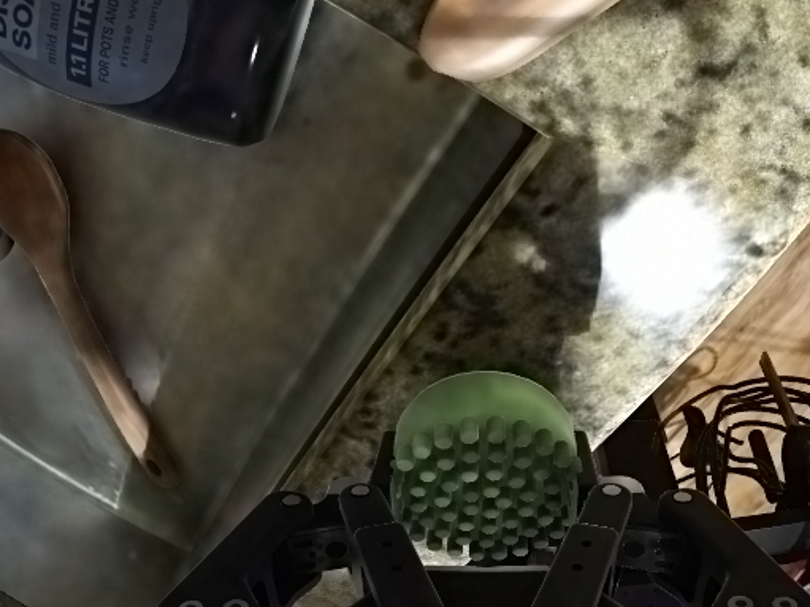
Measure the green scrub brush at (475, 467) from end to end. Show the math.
Real span ≈ 5.5 cm
Edge pixels: (394, 484), (576, 447)
Span in pixels = √((576 − 394)² + (484 − 447)²) = 186 px
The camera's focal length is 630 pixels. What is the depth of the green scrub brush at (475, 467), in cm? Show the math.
Depth = focal length × real span / span in pixels = 630 × 5.5 / 186 = 18.6 cm
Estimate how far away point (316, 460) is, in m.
0.238
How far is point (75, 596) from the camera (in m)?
0.403
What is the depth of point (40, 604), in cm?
37.6
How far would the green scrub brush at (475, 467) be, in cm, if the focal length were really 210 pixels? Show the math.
Depth = focal length × real span / span in pixels = 210 × 5.5 / 186 = 6.2 cm
